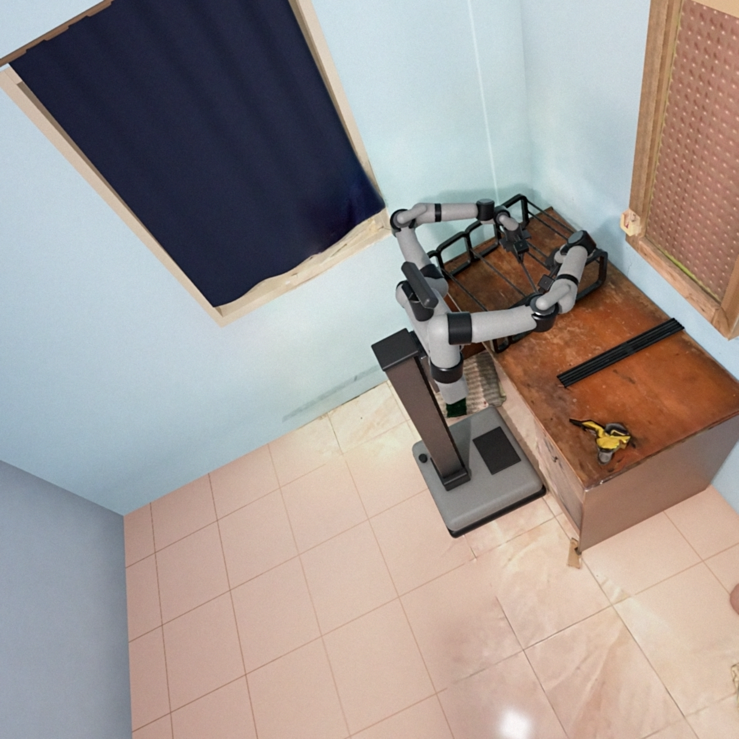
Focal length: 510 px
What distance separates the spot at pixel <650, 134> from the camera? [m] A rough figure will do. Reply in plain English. 1.4 m or so.
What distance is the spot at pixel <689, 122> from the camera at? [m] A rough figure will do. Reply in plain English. Roughly 1.3 m from the viewpoint.
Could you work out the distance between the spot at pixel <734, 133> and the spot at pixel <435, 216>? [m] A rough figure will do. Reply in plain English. About 0.8 m, straight-line.
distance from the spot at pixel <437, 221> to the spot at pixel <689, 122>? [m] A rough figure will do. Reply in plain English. Around 0.7 m, point to point.
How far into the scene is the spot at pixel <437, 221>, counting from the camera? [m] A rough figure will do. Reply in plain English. That's 1.7 m.
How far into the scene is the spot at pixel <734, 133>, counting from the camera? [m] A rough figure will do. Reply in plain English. 1.2 m or so.
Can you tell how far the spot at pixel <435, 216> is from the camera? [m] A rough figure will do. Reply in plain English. Close to 1.7 m.
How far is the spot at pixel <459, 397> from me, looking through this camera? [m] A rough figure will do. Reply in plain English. 1.7 m from the camera.
